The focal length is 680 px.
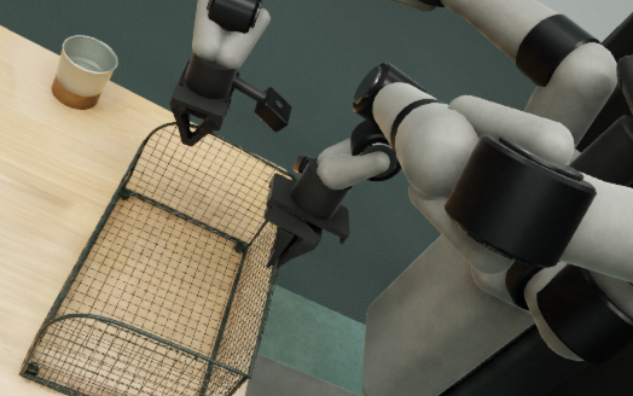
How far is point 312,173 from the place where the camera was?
0.76 m

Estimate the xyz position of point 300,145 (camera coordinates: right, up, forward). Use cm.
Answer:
(-5.4, 17.4, 225.5)

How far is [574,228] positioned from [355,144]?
32.4 cm

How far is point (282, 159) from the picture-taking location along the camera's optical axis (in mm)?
2160

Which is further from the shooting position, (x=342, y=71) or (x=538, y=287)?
(x=342, y=71)

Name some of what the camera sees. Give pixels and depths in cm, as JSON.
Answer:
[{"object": "black wire basket", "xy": [30, 373], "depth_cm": 74.4}, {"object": "silver steel cup", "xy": [93, 64], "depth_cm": 105.0}]

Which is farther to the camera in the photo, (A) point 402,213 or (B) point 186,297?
(A) point 402,213

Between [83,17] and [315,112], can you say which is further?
[315,112]

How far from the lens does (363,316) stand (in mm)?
1901

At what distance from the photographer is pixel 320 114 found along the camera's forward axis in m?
2.44

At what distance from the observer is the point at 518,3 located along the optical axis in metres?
0.86

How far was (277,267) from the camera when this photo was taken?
2.637 feet

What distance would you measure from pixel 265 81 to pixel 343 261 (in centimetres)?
75.4

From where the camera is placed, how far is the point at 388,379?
911 millimetres

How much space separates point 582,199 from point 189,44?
6.648 feet

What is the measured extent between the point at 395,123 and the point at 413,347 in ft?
1.28

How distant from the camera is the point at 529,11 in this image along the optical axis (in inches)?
33.20

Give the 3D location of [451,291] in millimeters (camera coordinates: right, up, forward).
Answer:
(166, -115, 840)
